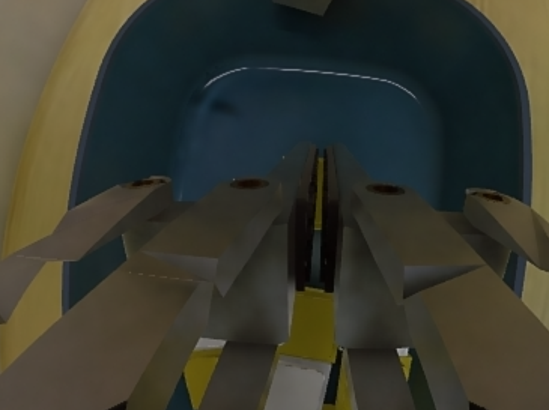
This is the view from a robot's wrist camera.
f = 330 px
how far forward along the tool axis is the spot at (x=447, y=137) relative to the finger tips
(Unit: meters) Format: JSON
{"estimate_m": 0.025}
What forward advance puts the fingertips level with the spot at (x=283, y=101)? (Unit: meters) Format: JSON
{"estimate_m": 0.039}
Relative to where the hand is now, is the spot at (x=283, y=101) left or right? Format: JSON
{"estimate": "left"}
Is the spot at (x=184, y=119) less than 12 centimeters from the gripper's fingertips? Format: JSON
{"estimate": true}
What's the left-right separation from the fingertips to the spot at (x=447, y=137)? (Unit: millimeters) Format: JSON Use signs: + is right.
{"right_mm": 60}
